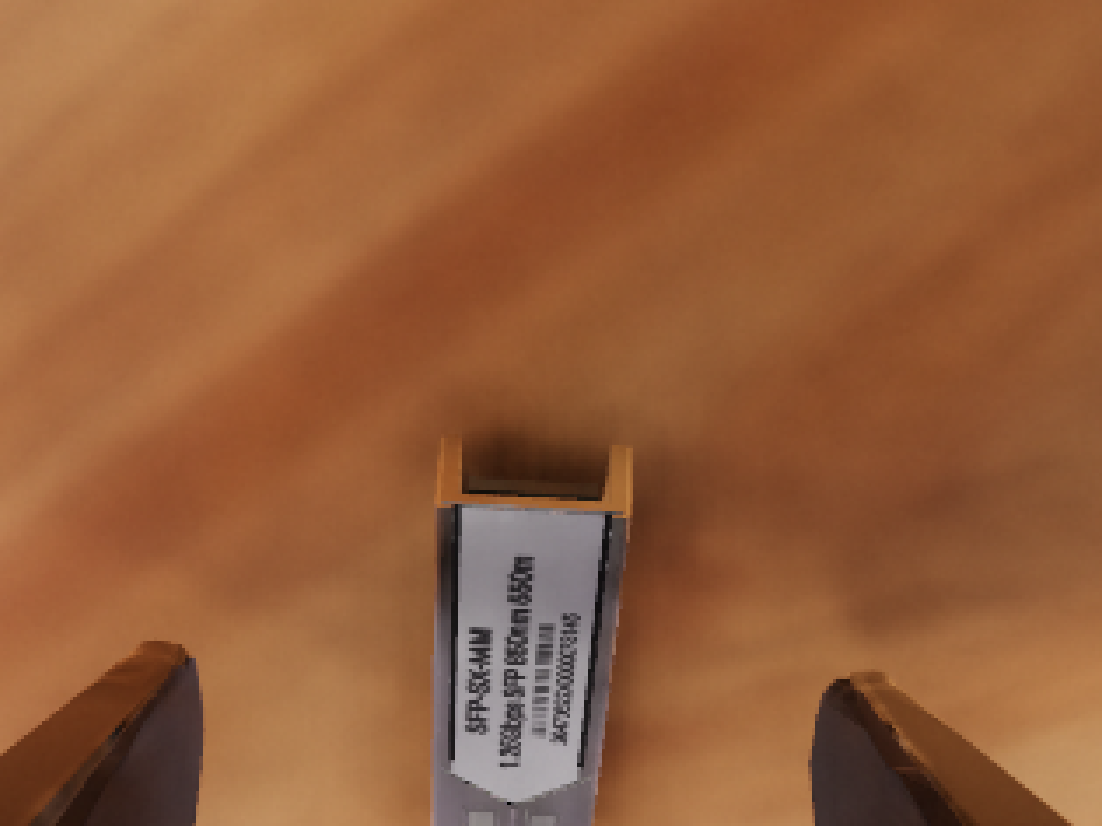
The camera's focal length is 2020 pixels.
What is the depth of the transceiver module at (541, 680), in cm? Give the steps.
Real size ~ 1.3 cm
Opposite edges: (434, 674), (607, 685)
Size in the image = sqrt((607 - 434)**2 + (685 - 674)**2) = 173 px
Distance from the camera = focal length * real size / size in the image = 2020 * 1.3 / 173 = 15.2 cm
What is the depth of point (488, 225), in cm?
12.7
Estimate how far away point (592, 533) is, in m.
0.137
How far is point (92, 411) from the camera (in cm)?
14.3
